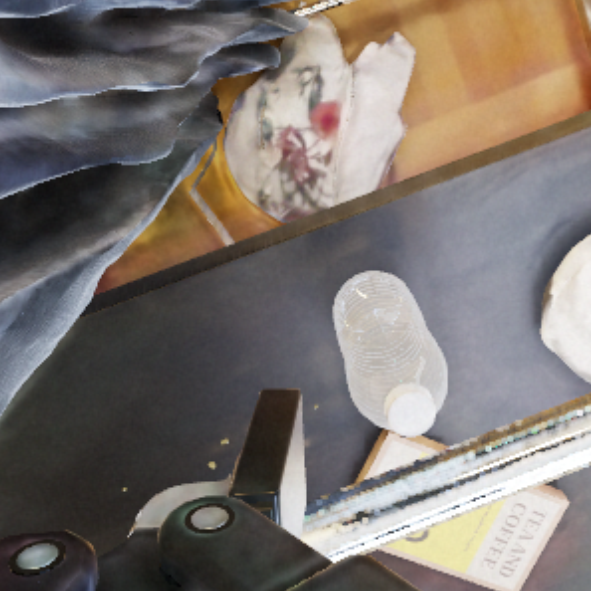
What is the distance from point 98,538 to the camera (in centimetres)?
75.5

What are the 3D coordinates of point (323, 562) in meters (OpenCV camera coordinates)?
(0.003, 0.029, 0.100)

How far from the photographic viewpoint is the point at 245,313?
69.6cm

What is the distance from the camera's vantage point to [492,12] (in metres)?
1.053

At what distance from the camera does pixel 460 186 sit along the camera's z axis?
2.183 feet

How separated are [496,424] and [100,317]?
0.331m

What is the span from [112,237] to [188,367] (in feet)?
0.582

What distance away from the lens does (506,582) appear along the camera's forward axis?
0.764 meters

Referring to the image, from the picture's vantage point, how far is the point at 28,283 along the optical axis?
463 millimetres

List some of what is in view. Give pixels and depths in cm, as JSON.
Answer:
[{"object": "dark cloth", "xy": [66, 136], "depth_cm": 43.0}, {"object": "clear plastic water bottle", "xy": [369, 321], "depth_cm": 58.5}]

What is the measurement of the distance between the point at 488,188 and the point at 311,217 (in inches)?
5.73

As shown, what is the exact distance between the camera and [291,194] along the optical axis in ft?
3.495

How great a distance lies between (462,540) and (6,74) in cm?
57.7

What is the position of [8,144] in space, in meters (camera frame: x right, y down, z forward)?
(-0.114, -0.062, 0.369)

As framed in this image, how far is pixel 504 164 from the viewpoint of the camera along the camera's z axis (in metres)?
0.660
